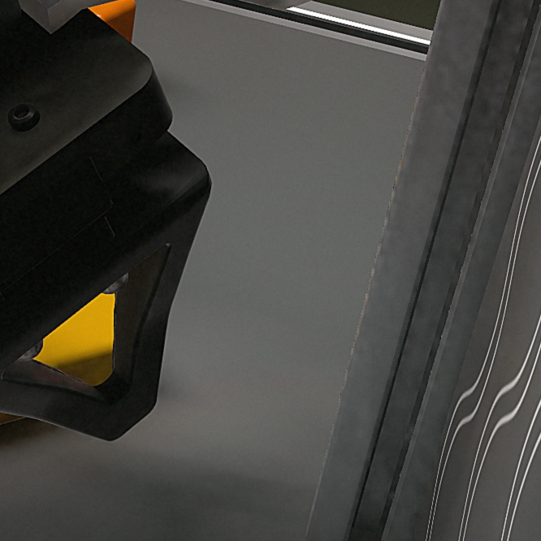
Prompt: What's the camera's distance to pixel (x=427, y=146)?
Response: The picture puts pixel (x=427, y=146) at a depth of 0.357 meters.

Prompt: Estimate the extra distance from the camera to pixel (x=353, y=188) compared with pixel (x=506, y=360).
Response: Pixel (x=353, y=188) sits deeper in the scene than pixel (x=506, y=360), by 0.234 meters.

Prompt: Based on this photo, what's the distance between pixel (x=37, y=231) and pixel (x=506, y=360)?
Response: Measured in 3D, the distance from pixel (x=37, y=231) to pixel (x=506, y=360) is 0.094 meters.

